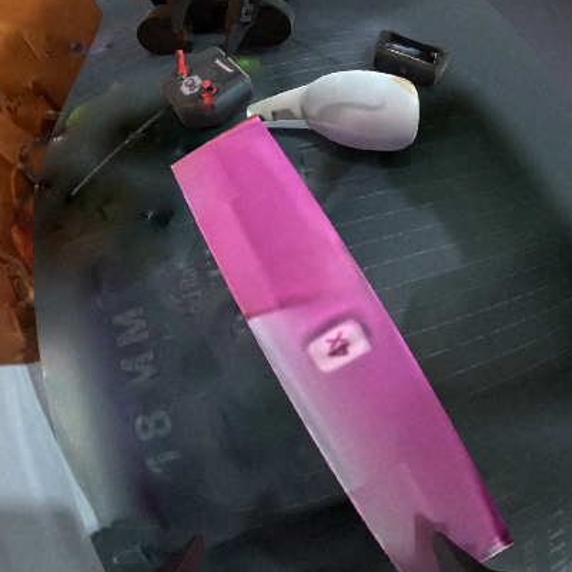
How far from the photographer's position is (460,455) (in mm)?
123

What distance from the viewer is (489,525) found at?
113mm

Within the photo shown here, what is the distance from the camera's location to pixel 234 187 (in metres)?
0.163

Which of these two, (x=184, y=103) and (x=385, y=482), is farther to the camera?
(x=184, y=103)

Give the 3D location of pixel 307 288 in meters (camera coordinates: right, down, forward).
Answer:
(0.009, 0.001, 0.148)

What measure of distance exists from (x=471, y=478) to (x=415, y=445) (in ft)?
0.102

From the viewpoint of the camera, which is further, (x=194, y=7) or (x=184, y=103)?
(x=194, y=7)

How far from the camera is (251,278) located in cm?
15.4

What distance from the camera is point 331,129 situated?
10.39 inches

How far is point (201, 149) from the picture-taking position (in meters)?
0.171

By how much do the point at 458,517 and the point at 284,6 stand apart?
1.456 ft

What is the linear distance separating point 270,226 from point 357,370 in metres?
0.073

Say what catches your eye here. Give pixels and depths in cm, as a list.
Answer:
- pink cardboard box (290, 236): 15.3 cm
- dark hollow casing (391, 60): 30.0 cm

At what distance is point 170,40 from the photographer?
32.7cm

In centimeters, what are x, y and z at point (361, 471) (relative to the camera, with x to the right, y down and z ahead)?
(3.1, 7.7, 13.1)

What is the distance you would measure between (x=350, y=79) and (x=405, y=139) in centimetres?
6.6

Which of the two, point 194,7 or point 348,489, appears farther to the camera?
point 194,7

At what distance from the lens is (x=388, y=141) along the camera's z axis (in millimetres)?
260
